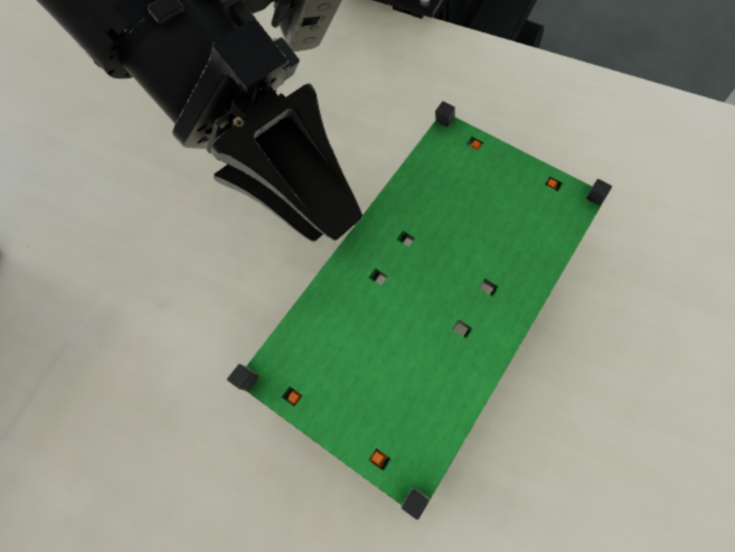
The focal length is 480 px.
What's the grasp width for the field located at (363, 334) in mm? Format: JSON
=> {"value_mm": 117}
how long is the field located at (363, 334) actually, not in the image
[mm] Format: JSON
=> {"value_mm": 205}
